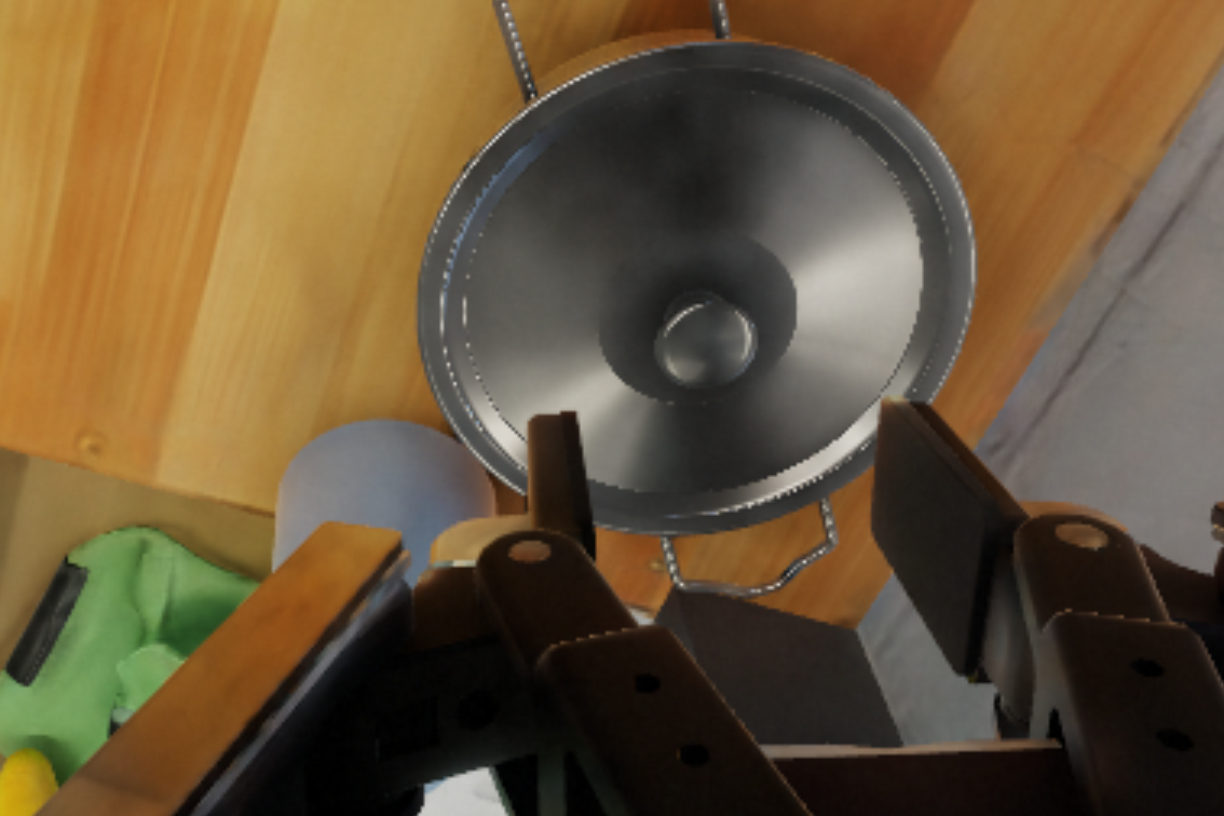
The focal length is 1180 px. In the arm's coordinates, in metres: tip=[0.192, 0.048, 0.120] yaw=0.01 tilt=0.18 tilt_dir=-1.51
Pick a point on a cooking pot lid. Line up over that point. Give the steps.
Cooking pot lid: pixel (629, 195)
Where the gripper would land: (688, 353)
Error right in the image ~ -0.009 m
Error up in the image ~ 0.024 m
Image right, in the arm's axes = (cos(yaw), sin(yaw)) = (cos(0.01), sin(0.01)) = (1.000, 0.010)
Image up, in the arm's axes = (-sin(yaw), cos(yaw)) = (-0.010, 1.000)
Move = error right * image right + error up * image up = -0.009 * (1.000, 0.010) + 0.024 * (-0.010, 1.000) = (-0.009, 0.024) m
New position = tip + move = (0.192, 0.048) + (-0.009, 0.024) = (0.183, 0.072) m
Distance to move = sqrt((-0.009)**2 + 0.024**2) = 0.026 m
Lined up before moving (within 0.02 m)? 0.026 >= 0.02, so no
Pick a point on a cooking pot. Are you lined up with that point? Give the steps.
Cooking pot: pixel (646, 43)
Where the gripper would land: (688, 353)
Error right in the image ~ -0.005 m
Error up in the image ~ 0.044 m
Image right, in the arm's axes = (cos(yaw), sin(yaw)) = (cos(0.01), sin(0.01)) = (1.000, 0.010)
Image up, in the arm's axes = (-sin(yaw), cos(yaw)) = (-0.010, 1.000)
Move = error right * image right + error up * image up = -0.005 * (1.000, 0.010) + 0.044 * (-0.010, 1.000) = (-0.005, 0.044) m
New position = tip + move = (0.192, 0.048) + (-0.005, 0.044) = (0.187, 0.092) m
Distance to move = sqrt((-0.005)**2 + 0.044**2) = 0.044 m
Lined up (within 0.02 m)? 0.044 >= 0.02, so no
